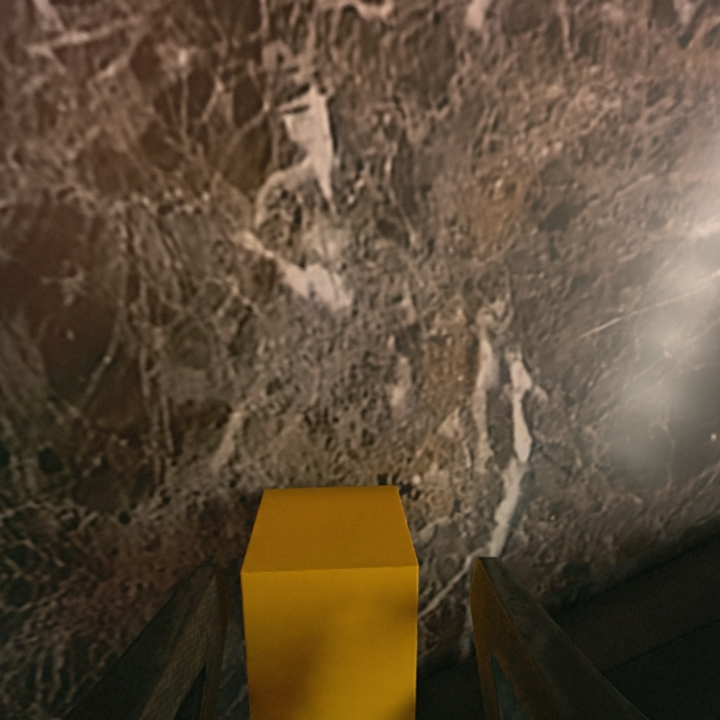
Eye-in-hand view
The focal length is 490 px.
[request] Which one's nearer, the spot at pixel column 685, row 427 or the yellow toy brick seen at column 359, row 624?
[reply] The yellow toy brick seen at column 359, row 624
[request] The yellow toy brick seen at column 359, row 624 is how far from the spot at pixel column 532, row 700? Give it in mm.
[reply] 32 mm
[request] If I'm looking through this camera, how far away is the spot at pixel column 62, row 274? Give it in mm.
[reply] 103 mm
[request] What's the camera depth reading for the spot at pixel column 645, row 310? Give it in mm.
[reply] 113 mm
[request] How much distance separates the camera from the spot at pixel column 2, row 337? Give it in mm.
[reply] 106 mm
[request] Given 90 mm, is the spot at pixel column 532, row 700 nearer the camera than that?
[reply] Yes
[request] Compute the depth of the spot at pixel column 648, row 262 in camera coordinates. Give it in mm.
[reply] 110 mm
